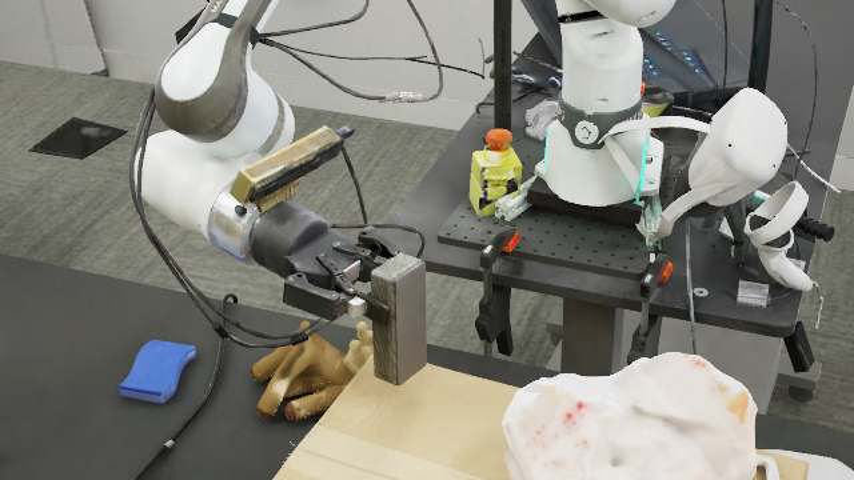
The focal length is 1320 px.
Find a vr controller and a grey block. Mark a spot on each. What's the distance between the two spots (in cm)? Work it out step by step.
Vr controller: pixel (778, 267), depth ≈ 175.6 cm
Grey block: pixel (403, 294), depth ≈ 127.8 cm
Gap in the image plane ≈ 49.2 cm
Depth gap = 175.6 − 127.8 = 47.8 cm
Total distance = √(gap in the image plane² + depth gap²) = √(49.2² + 47.8²) = 68.6 cm
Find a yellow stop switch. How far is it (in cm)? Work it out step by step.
Location: (497, 156)
Edges: (495, 129), (495, 210)
Span in pixels = 210 − 129 = 81 px
True span ≈ 11.9 cm
Depth = focal length × true span ÷ span in pixels = 1320 × 11.9 ÷ 81 = 193.9 cm
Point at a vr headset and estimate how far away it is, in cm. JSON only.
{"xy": [741, 130], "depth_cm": 168.6}
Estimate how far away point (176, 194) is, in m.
1.382
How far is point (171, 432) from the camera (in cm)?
172.5
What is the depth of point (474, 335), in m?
3.129
